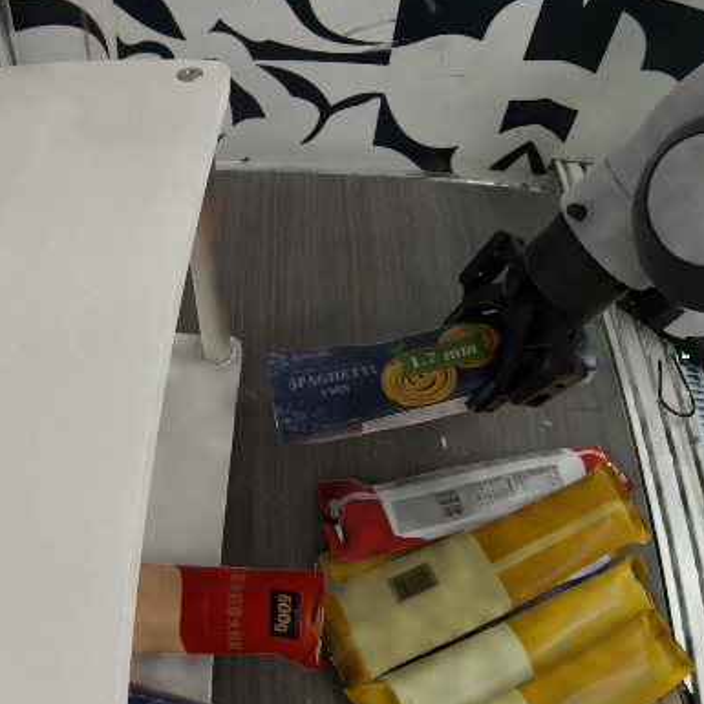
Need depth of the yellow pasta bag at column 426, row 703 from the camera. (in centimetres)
47.0

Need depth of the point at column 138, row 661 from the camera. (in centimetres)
43.9

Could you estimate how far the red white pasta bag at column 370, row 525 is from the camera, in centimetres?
54.8

